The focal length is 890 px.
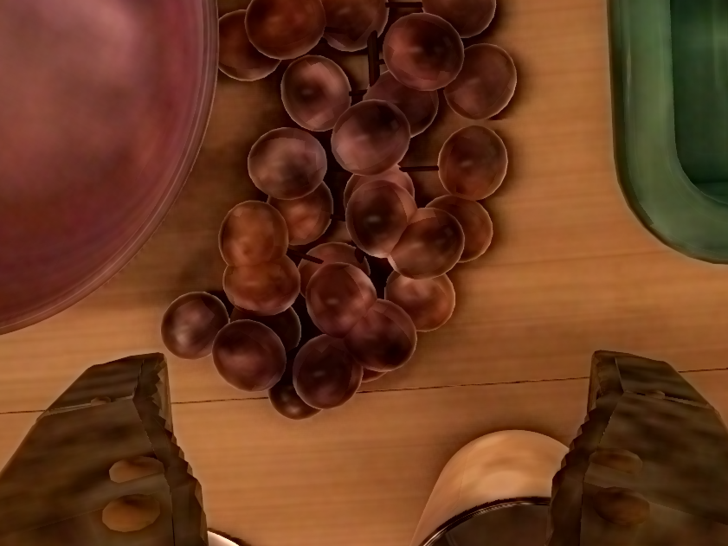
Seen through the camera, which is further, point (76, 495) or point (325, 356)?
point (325, 356)

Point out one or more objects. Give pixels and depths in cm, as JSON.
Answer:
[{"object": "dark red grapes", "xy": [263, 336], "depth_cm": 25.4}]

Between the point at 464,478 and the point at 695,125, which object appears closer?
the point at 464,478

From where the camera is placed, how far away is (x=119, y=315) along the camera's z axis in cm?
29.0

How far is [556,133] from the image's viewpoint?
267 millimetres

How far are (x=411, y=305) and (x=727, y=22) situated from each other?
122mm

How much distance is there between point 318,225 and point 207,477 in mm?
96

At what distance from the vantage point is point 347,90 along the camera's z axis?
258mm

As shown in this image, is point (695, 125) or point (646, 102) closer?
point (646, 102)

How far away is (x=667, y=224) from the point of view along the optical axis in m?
0.195

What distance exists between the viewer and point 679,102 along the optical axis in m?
0.257

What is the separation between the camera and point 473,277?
0.905 ft

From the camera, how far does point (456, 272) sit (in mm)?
276

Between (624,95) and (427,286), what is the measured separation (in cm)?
8.8

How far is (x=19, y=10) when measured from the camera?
27.2 centimetres

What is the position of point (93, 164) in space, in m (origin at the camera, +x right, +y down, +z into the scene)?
(-0.083, -0.033, 0.273)

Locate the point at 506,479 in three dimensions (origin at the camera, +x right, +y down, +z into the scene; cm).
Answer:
(3.5, 5.1, 22.0)

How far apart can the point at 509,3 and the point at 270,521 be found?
0.596 ft
